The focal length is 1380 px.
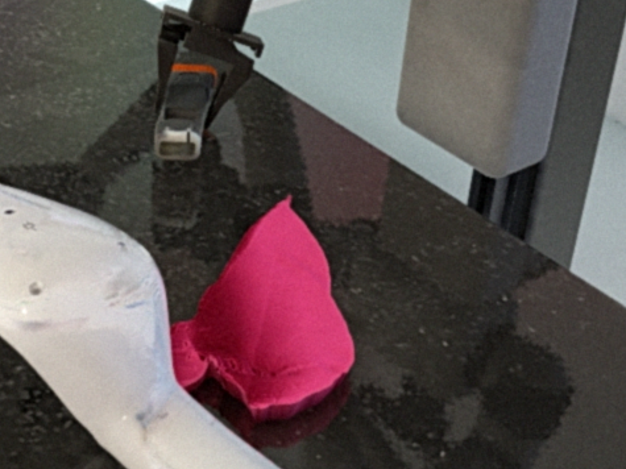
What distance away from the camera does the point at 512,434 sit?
42.14 inches

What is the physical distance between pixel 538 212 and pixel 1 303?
820 mm

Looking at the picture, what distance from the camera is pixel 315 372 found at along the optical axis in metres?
1.083

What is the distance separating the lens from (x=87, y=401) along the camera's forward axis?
0.976 meters

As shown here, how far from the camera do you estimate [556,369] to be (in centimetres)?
114.1

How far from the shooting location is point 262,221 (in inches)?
50.16

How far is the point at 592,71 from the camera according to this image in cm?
156.1

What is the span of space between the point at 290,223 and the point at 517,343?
24.2cm

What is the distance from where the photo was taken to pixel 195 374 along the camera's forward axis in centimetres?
107.4

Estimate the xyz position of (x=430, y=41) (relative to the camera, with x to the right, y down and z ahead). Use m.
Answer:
(0.126, -0.208, 1.483)

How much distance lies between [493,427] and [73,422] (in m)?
0.320

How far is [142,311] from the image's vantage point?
3.261ft

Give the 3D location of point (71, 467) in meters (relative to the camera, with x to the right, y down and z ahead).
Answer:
(-0.173, 0.167, 0.999)

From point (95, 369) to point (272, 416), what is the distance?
0.156 metres

